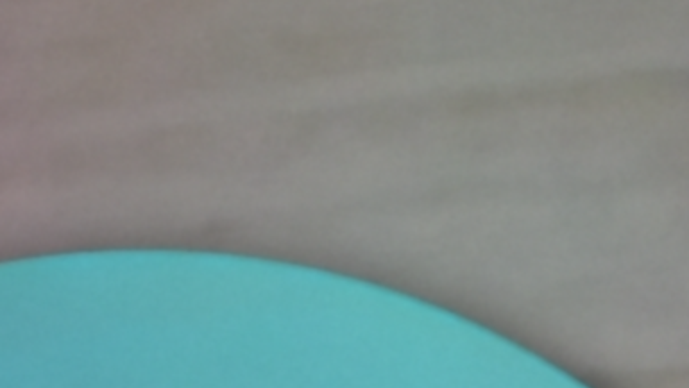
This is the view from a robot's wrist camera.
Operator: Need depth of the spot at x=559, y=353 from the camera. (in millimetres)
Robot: I'd estimate 250 millimetres.
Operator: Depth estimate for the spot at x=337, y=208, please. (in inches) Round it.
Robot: It's 10 inches away.
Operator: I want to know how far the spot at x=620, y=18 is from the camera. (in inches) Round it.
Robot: That's 11 inches.
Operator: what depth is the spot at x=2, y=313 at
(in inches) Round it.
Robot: It's about 9 inches away.
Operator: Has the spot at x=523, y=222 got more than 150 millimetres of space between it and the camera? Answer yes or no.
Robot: Yes
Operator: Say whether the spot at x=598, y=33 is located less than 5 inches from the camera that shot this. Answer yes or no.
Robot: No
